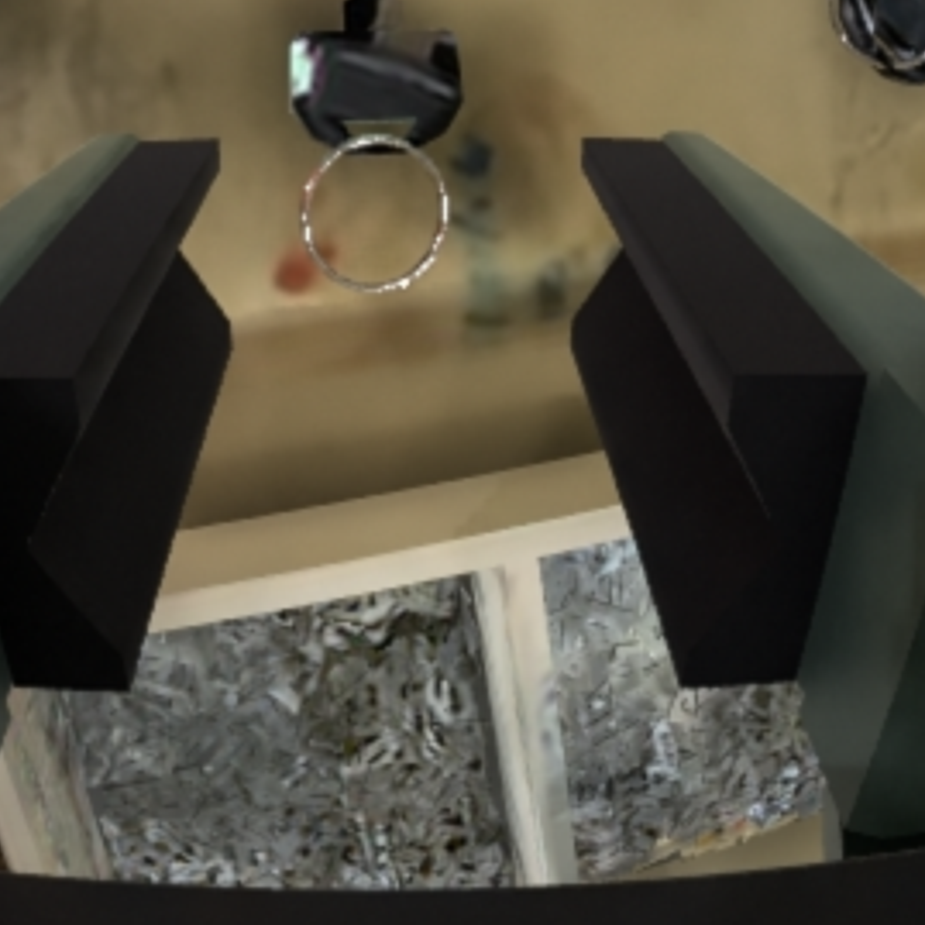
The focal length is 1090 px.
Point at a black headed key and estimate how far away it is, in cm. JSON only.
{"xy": [400, 70], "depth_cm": 16.5}
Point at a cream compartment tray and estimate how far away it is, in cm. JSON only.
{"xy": [503, 562], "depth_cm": 15.0}
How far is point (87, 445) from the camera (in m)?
0.069
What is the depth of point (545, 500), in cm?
16.2
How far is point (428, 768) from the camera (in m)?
0.185
